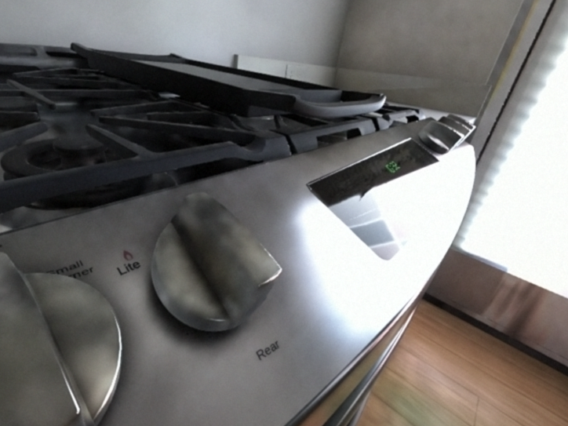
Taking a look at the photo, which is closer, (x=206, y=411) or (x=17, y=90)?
(x=206, y=411)

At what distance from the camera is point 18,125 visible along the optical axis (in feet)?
1.192

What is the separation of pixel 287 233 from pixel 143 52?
0.728m

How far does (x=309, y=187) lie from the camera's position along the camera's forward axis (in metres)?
0.220

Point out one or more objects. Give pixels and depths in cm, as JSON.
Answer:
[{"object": "black griddle", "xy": [198, 80], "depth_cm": 31.8}, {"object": "knob", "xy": [442, 143], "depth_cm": 44.8}]

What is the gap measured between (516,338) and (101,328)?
1722 millimetres

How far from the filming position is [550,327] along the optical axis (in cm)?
124.9

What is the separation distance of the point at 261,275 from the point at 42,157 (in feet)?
0.906

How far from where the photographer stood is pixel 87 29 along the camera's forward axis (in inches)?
22.09

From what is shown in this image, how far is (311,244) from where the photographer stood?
180mm

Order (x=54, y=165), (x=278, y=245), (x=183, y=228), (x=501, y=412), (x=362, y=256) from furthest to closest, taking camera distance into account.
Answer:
1. (x=501, y=412)
2. (x=54, y=165)
3. (x=362, y=256)
4. (x=278, y=245)
5. (x=183, y=228)

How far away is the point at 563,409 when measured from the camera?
1.129m

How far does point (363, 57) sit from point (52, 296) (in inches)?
58.68

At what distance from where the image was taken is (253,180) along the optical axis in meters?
0.196

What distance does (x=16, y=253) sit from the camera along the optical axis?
0.330 feet

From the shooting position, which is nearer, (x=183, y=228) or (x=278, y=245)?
(x=183, y=228)

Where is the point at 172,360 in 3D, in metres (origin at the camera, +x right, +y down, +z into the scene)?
(-0.042, 0.054, 0.103)

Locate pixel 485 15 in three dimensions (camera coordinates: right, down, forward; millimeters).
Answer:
(704, -700, 1030)
